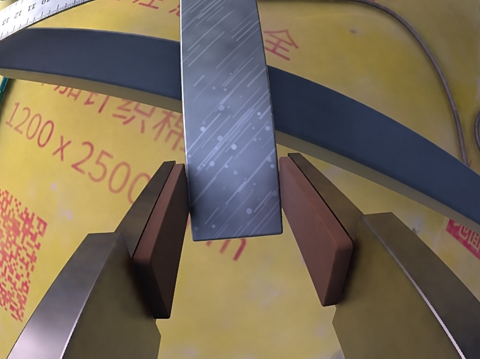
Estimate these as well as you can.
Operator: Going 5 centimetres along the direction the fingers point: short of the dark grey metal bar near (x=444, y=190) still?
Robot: No.
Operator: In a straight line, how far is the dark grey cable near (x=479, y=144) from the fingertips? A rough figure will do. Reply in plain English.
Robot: Measured from the fingertips, the dark grey cable near (x=479, y=144) is 31 centimetres away.
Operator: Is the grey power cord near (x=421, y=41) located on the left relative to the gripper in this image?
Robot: No.
